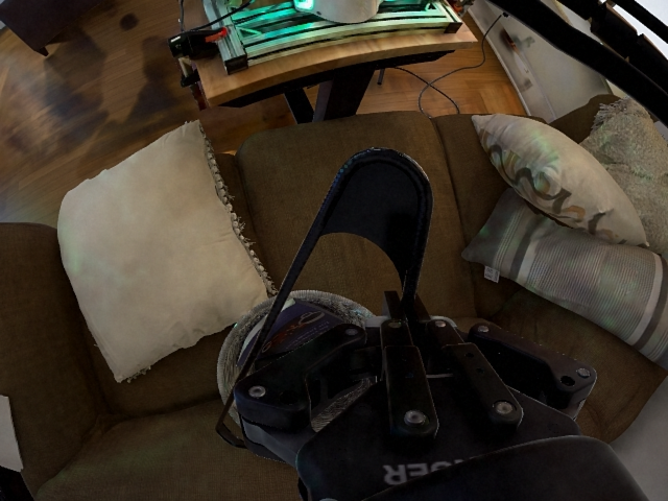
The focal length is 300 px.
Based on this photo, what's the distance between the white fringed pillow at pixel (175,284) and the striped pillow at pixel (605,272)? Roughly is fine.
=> around 91 centimeters
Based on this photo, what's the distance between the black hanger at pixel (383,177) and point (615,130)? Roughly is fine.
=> around 106 centimeters
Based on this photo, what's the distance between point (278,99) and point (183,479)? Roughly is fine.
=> around 135 centimeters
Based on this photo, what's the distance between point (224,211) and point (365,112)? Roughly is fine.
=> around 92 centimeters
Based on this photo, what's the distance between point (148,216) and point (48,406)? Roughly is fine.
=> around 51 centimeters
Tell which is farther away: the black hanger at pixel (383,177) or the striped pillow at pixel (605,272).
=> the striped pillow
